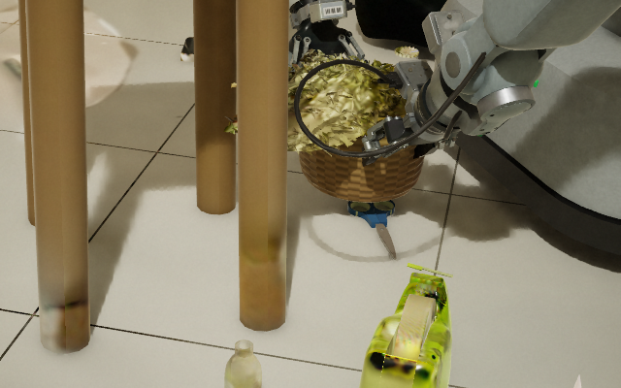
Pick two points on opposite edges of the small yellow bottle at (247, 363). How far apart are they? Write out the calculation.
Actual span ≈ 3.2 cm
Endpoints: (227, 363), (259, 363)
Span in the image = 259 − 227 = 32 px
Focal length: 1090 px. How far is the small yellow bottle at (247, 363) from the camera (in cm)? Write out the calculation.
Depth = focal length × actual span ÷ span in the image = 1090 × 3.2 ÷ 32 = 109.0 cm
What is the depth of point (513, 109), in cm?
109.2
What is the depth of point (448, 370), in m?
1.103
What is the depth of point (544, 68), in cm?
136.5
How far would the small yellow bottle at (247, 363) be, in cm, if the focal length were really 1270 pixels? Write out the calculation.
Depth = focal length × actual span ÷ span in the image = 1270 × 3.2 ÷ 32 = 127.0 cm
